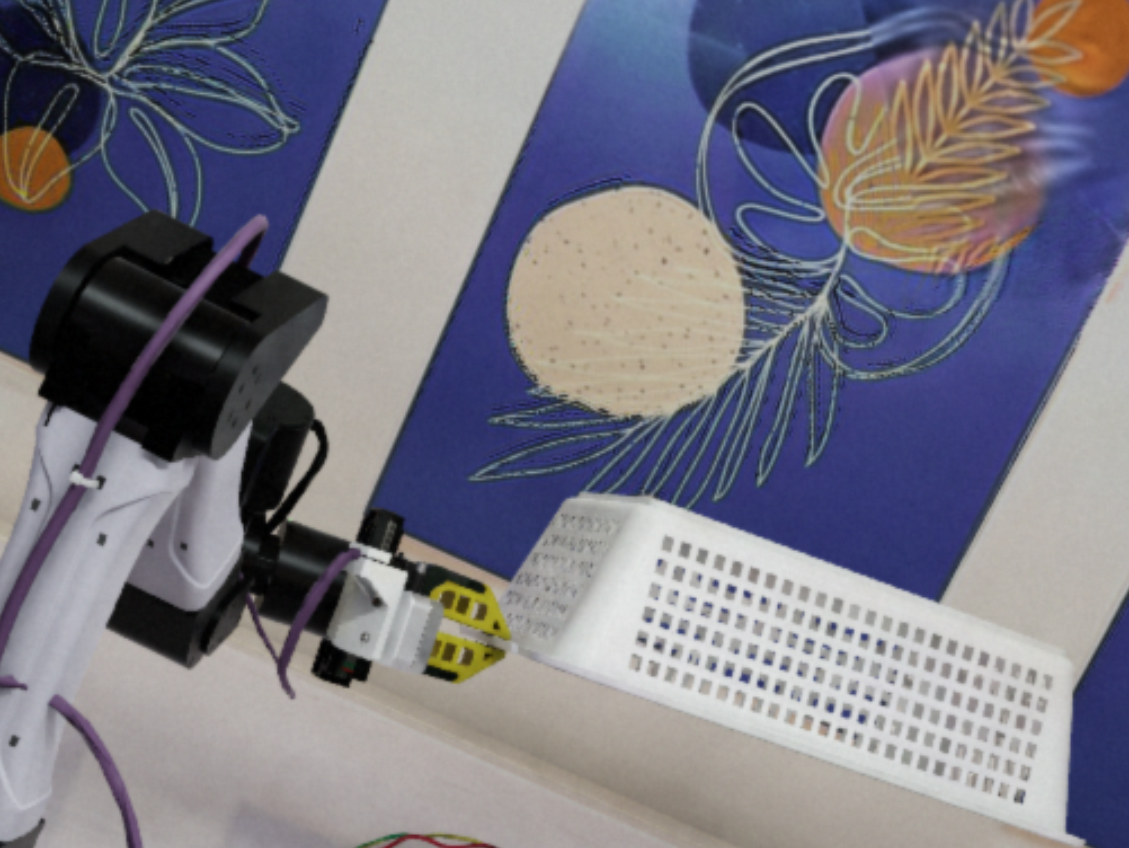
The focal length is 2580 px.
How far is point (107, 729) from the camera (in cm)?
172.0
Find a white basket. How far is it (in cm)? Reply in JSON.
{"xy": [616, 583], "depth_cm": 140.8}
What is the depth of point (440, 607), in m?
1.396
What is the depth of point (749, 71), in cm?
180.9
